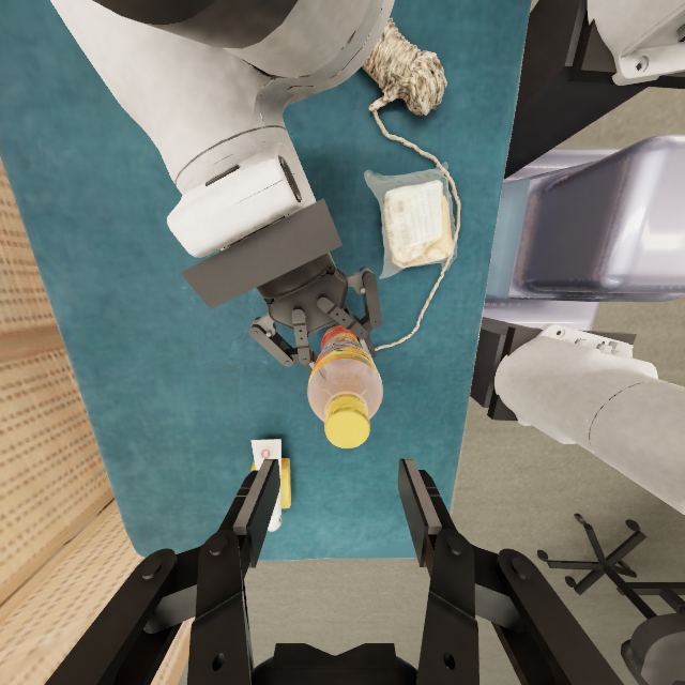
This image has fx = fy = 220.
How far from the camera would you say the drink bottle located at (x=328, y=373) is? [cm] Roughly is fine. ~18 cm
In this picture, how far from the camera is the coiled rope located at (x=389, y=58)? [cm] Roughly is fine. ~25 cm
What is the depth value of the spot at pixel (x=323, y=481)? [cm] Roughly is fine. ~45 cm
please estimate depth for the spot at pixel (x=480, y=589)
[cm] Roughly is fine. ~7 cm
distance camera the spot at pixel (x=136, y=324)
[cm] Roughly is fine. ~37 cm
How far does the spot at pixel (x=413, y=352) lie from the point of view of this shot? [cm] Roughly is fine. ~38 cm
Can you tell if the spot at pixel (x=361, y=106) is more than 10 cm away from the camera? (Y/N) Y
